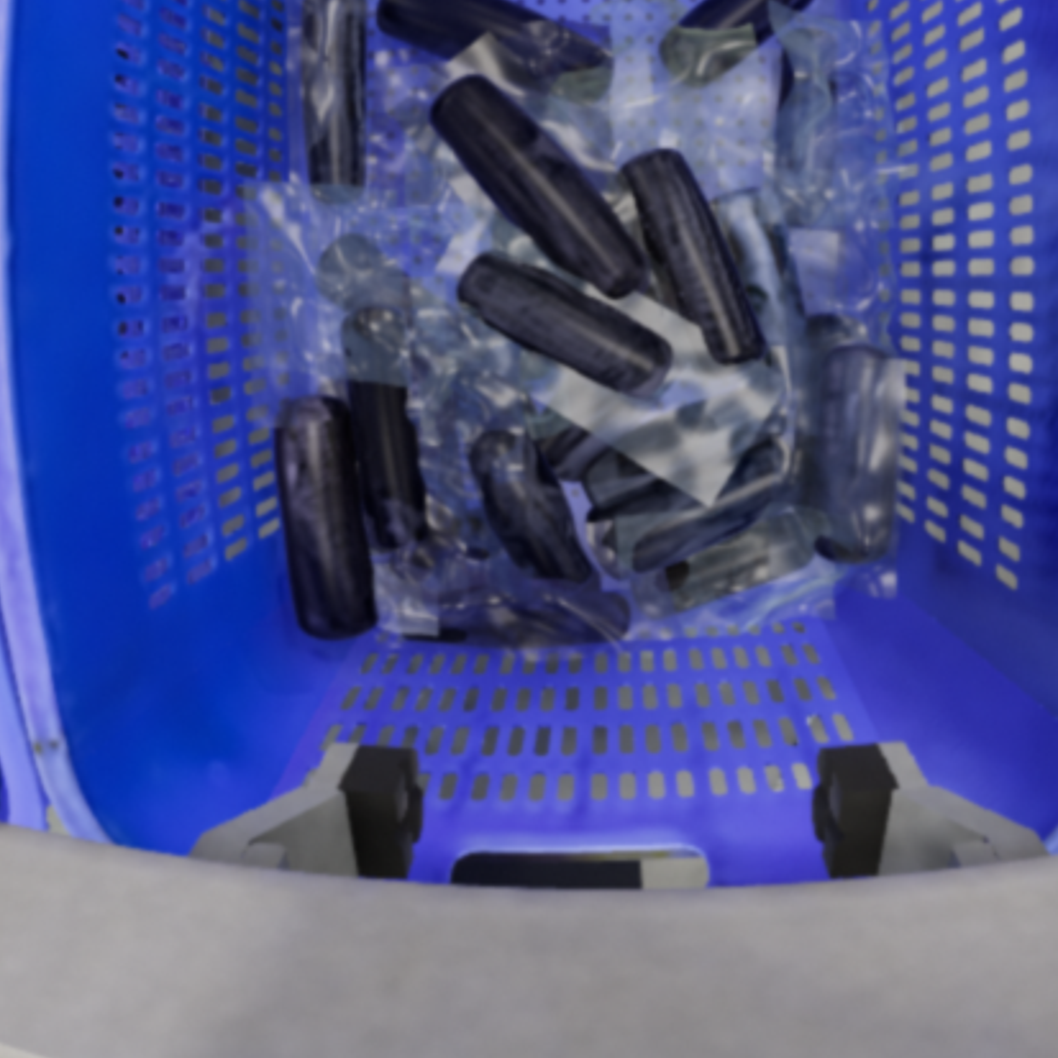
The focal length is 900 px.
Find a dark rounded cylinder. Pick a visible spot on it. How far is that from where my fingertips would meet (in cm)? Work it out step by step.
Where the fingertips would meet: at (618, 780), depth ≈ 14.8 cm
Dark rounded cylinder: at (505, 142), depth ≈ 44.9 cm
Forward = object depth − fingertip depth = 44.9 − 14.8 = 30.1 cm
Right of the fingertips ≈ -5.7 cm
Down from the fingertips ≈ -21.7 cm
Total distance = √(forward² + right² + down²) = √(30.1² + (-5.7)² + (-21.7)²) = 37.5 cm
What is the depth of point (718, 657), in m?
0.591
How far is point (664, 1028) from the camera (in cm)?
7.3
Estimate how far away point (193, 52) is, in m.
0.383
